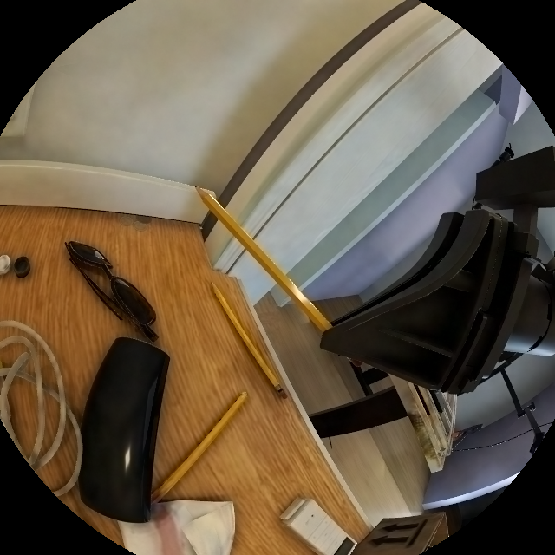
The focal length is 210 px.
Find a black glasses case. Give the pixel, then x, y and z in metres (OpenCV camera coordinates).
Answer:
(116, 393), at (-0.119, 0.086, 0.111)

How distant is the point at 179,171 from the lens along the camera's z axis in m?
0.26

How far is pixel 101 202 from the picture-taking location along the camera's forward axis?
207 millimetres

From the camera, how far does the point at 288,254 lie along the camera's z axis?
33.8 cm

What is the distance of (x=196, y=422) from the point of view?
0.515 ft

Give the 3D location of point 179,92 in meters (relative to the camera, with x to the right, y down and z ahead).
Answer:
(-0.112, -0.210, 0.161)

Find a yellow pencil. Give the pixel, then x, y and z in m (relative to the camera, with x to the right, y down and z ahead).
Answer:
(293, 292), at (0.009, 0.009, 0.125)

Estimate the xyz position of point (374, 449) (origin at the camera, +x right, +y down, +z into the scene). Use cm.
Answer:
(73.4, 130.6, 113.9)

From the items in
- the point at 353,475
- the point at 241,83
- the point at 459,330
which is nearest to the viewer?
the point at 459,330

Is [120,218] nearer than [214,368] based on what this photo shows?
No

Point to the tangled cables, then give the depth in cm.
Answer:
[48,352], 7.6 cm

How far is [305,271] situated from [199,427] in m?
1.25

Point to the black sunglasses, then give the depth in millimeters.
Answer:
(140,315), 174 millimeters

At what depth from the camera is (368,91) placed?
5.55 inches

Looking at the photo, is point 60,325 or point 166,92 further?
point 166,92

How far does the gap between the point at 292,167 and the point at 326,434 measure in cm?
90.2

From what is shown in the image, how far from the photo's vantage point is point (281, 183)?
0.709ft

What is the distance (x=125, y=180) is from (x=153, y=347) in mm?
210

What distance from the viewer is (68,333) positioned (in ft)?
0.40

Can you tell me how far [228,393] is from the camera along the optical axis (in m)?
0.20

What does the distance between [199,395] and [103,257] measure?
183 millimetres
